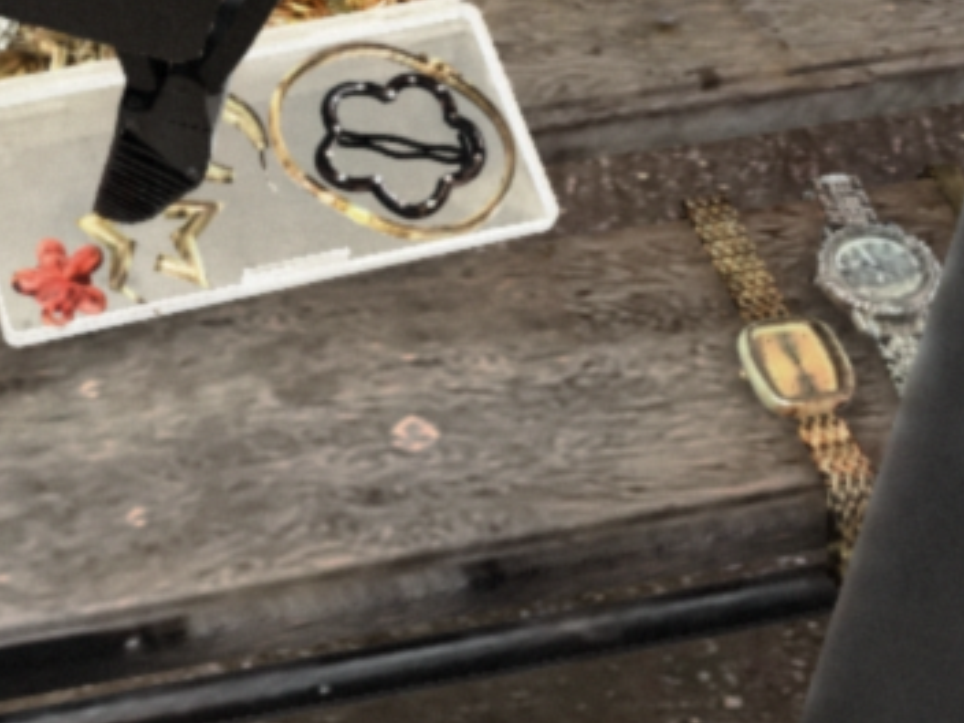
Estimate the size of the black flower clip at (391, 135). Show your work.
Real size ≈ 4.7 cm
Edge pixels: (320, 104), (478, 174)
Size in the image = √((478 − 320)² + (174 − 104)²) = 173 px
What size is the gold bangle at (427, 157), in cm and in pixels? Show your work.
Real size ≈ 6.9 cm
Edge pixels: (287, 74), (503, 203)
Size in the image = √((503 − 287)² + (203 − 74)²) = 252 px
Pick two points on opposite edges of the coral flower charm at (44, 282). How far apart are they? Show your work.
Real size ≈ 2.1 cm
Edge pixels: (11, 282), (93, 282)
Size in the image = 93 − 11 = 82 px
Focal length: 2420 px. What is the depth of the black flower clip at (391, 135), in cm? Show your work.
Depth = focal length × real size ÷ size in the image = 2420 × 4.7 ÷ 173 = 65.7 cm
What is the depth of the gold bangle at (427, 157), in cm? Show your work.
Depth = focal length × real size ÷ size in the image = 2420 × 6.9 ÷ 252 = 66.3 cm
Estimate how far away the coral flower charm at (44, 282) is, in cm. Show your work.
Depth = focal length × real size ÷ size in the image = 2420 × 2.1 ÷ 82 = 62.0 cm
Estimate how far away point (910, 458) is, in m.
0.34
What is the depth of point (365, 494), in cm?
59.1
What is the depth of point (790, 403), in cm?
60.9
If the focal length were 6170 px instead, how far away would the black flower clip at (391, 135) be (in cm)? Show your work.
Depth = focal length × real size ÷ size in the image = 6170 × 4.7 ÷ 173 = 167.6 cm
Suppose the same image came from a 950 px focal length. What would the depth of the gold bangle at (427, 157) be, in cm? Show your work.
Depth = focal length × real size ÷ size in the image = 950 × 6.9 ÷ 252 = 26.0 cm
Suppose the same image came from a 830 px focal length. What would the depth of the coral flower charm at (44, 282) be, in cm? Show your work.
Depth = focal length × real size ÷ size in the image = 830 × 2.1 ÷ 82 = 21.3 cm
